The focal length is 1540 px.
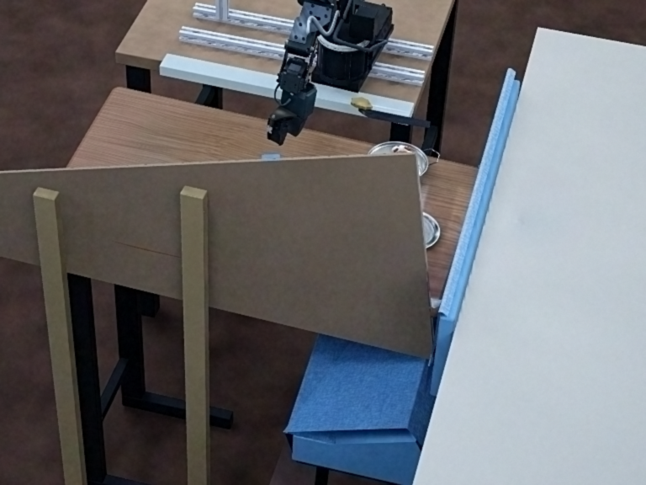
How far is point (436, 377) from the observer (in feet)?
7.22

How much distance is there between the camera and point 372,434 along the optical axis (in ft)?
7.68

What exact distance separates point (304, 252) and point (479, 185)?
282 mm

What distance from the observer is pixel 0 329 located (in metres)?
3.17

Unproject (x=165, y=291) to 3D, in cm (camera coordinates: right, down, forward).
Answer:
(-24.9, 7.8, 243.2)

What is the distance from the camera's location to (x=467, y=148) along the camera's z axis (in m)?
3.67

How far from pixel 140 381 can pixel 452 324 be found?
101.0 cm

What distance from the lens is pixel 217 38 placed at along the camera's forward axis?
276.7 centimetres

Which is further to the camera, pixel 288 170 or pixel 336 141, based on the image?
pixel 336 141

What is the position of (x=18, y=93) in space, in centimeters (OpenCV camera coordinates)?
(-74.3, -36.5, 376.1)

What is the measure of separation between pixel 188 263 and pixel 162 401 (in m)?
0.72

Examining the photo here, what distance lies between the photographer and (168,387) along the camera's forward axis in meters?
3.07

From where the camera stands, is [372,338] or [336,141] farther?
[336,141]

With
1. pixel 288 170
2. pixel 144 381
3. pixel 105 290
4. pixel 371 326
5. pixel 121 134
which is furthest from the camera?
pixel 105 290

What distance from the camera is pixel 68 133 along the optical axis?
11.985 ft

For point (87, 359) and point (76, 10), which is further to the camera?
point (76, 10)

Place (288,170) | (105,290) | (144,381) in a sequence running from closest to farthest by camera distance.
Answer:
1. (288,170)
2. (144,381)
3. (105,290)

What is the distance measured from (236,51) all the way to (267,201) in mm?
605

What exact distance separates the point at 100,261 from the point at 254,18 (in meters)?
0.63

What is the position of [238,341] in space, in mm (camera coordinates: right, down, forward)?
(-174, 204, 3173)

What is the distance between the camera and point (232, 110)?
3745mm

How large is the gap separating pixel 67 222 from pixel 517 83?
2.509 feet

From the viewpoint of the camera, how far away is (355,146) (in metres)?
2.58
